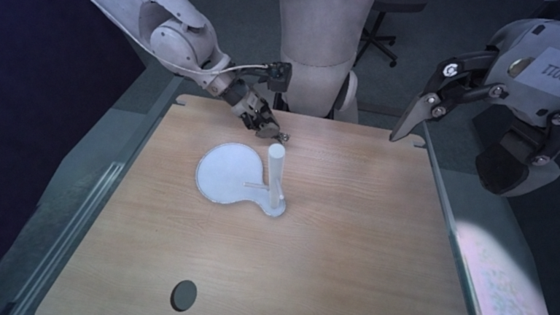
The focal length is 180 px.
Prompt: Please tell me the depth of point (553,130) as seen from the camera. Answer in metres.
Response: The camera is 0.128 metres from point (553,130).

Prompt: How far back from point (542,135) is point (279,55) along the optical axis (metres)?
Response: My estimate is 1.619 metres.

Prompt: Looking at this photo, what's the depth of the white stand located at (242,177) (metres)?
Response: It's about 0.468 metres away.

